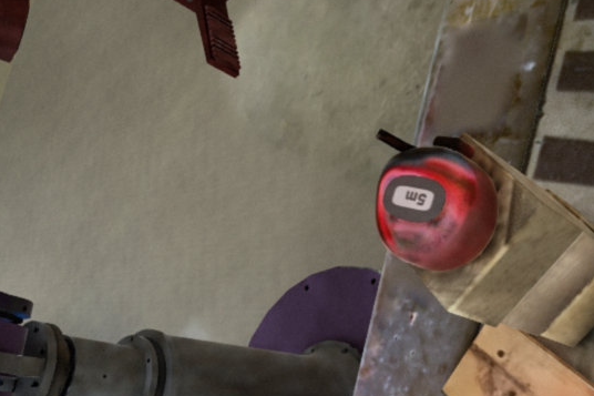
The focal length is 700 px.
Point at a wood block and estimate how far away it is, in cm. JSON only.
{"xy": [587, 312], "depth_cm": 54.6}
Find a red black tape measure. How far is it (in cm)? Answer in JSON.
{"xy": [441, 199], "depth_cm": 40.5}
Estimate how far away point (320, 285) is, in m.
1.432
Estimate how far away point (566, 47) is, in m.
0.659
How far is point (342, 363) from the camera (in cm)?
129.6
